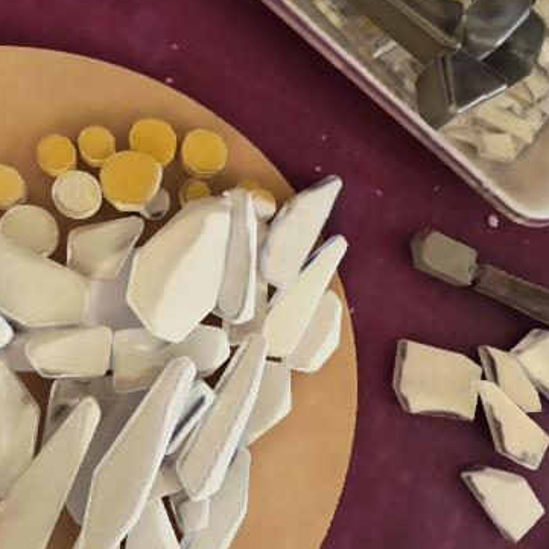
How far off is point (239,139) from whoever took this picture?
Around 14.9 centimetres.

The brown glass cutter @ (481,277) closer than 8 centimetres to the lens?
No.

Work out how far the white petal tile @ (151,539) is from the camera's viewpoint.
Around 11.7 centimetres.

